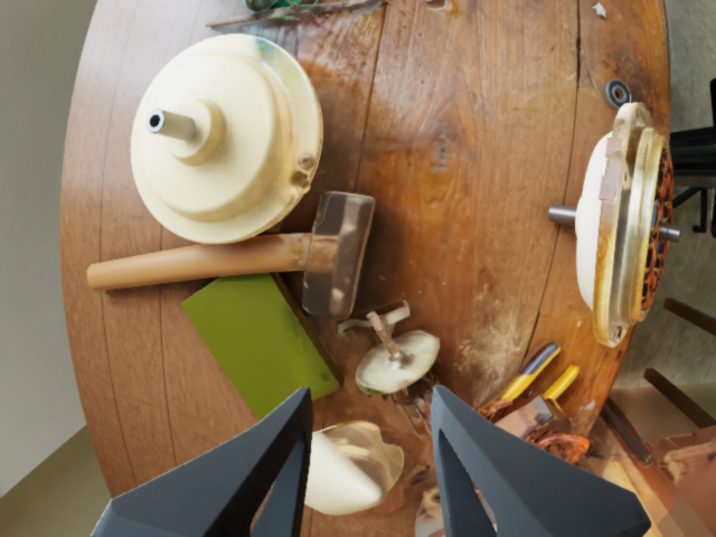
Where along the depth axis is the cream pointed cone at (341, 481), counting from the camera?
=> 28.0cm.
Let me know whether the cream fan housing at (197, 122) is farther from the camera than 9.4cm. (Y/N)
=> Y.
For this image, determine the depth of the sledgehammer at (339, 251).
=> 27.0cm.
What distance is the fan motor stator at (625, 251) from the camera at?
=> 17.2cm.
